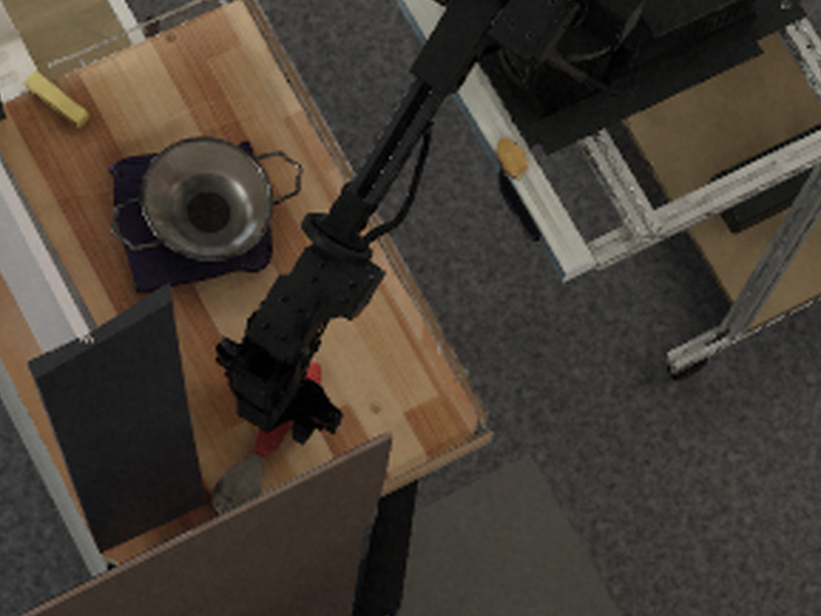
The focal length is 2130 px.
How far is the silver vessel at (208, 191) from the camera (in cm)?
159.8
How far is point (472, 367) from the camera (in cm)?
223.6
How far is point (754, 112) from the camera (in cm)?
225.4
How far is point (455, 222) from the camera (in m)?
2.278
